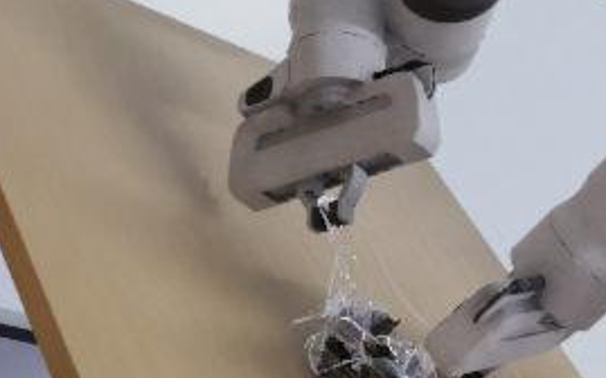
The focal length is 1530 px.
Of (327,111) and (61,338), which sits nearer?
(61,338)

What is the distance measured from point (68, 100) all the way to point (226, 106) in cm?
24.9

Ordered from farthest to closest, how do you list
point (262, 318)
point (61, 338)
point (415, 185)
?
point (415, 185) > point (262, 318) > point (61, 338)

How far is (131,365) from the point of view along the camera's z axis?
43.69 inches

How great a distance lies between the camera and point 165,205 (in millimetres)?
1341

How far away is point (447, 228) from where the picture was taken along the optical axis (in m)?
1.719

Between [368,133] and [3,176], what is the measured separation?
0.973ft

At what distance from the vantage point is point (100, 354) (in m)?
1.097

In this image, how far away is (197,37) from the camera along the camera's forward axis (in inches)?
67.38

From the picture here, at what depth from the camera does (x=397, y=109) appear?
1.279m

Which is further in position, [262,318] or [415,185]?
[415,185]

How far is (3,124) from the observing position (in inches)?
50.40

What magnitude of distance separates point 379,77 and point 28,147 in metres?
0.299

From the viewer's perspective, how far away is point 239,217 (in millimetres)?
1414

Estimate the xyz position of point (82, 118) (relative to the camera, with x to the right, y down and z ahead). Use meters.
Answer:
(-0.194, -0.062, 1.378)

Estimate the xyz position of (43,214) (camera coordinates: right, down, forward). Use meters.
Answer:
(-0.198, 0.020, 1.204)

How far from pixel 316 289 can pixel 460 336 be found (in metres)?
0.290
